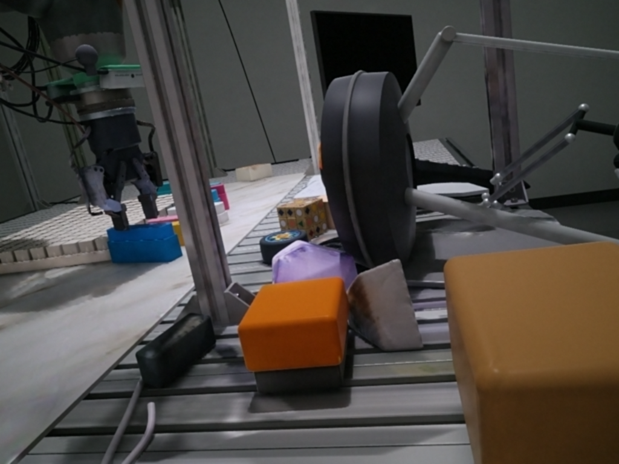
- Farther one, the power adapter located at (178, 350) or the long blue building block located at (150, 241)?
- The long blue building block
- Between the long blue building block located at (150, 241) and the grey angular wedge located at (379, 292), how far is it? Measure in cm.
- 46.6 cm
- Distance of the power adapter located at (178, 350) relative to the point at (537, 385)? Measure in cm.
- 30.4 cm
- I'd like to know the distance between the point at (30, 185) and the point at (113, 110). Measure in cm.
- 122.1 cm
- So how far away from us is the point at (30, 185) in this picture? Measure in cm.
- 168.7 cm
